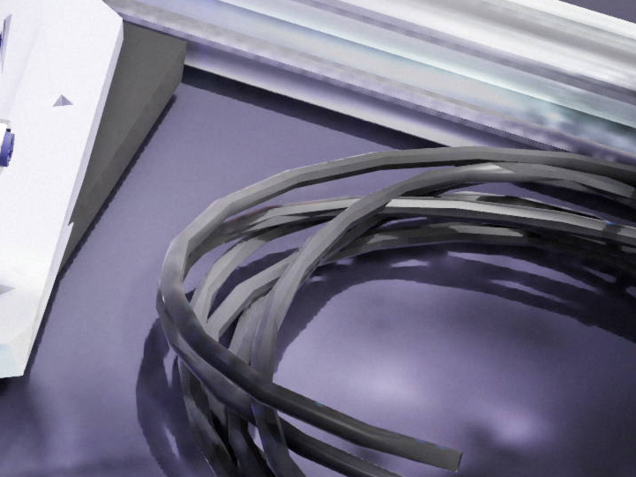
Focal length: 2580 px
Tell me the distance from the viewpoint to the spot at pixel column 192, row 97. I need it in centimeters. Estimated at 71.9 centimeters.
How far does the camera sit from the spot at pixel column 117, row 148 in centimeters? Roughly 66.3 centimeters from the viewpoint.
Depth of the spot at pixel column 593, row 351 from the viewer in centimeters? Roughly 65.9 centimeters.
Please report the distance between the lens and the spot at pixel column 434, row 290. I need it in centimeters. I'd say 66.8 centimeters.
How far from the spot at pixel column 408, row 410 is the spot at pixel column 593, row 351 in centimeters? Looks like 5.8 centimeters.
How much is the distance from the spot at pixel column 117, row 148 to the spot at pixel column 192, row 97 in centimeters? It comes to 6.0 centimeters.
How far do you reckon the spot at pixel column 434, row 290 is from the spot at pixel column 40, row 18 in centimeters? The distance is about 12.7 centimeters.
